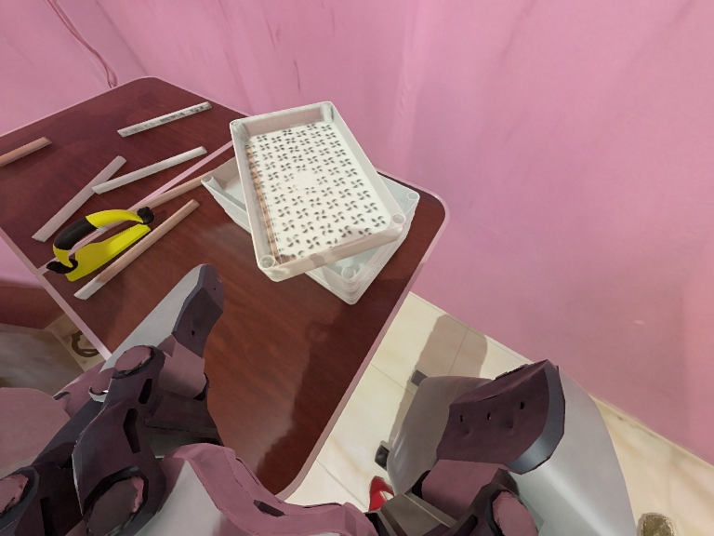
In this photo, of pixel 452,471 and the white pipe at 54,222, the one closer to the camera is pixel 452,471.
In the depth comparison of the white tray at 318,207 and pixel 466,506, the closer one is pixel 466,506.
Of pixel 188,338 and pixel 225,523, the more remote from the camera is pixel 188,338.
Pixel 471,499 is at a depth of 1.8 in.
The white pipe at 54,222 and pixel 466,506 are 29.3 in apart.
The white tray at 318,207 lies at a distance from pixel 292,195 of about 1.9 in.
From the lens, pixel 292,195 is about 12.4 in away.
